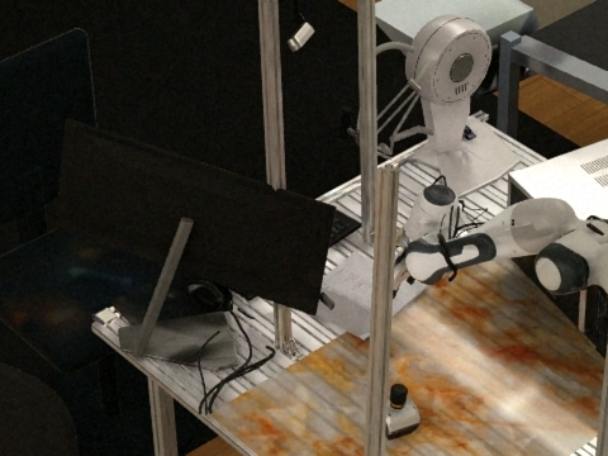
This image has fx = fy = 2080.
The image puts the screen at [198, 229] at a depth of 4.39 m.
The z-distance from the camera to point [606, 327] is 4.44 m.
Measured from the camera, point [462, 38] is 4.92 m away.
